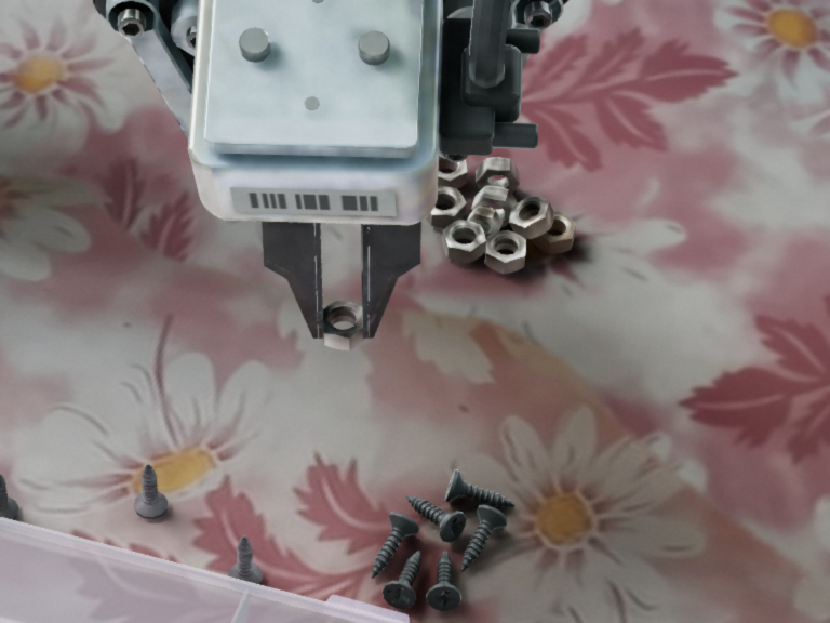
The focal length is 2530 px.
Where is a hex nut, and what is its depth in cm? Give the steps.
Pixel: (334, 337)
Edge pixels: (343, 300), (343, 350)
Size in the image = 350 - 300 = 50 px
Actual size ≈ 1.2 cm
Distance from the camera = focal length × actual size / size in the image = 2530 × 1.2 / 50 = 60.7 cm
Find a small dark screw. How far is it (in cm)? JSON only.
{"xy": [148, 502], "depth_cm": 59.6}
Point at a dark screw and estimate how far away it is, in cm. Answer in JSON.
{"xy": [401, 591], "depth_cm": 57.9}
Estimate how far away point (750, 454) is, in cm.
61.7
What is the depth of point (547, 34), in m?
0.71
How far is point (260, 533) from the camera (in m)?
0.60
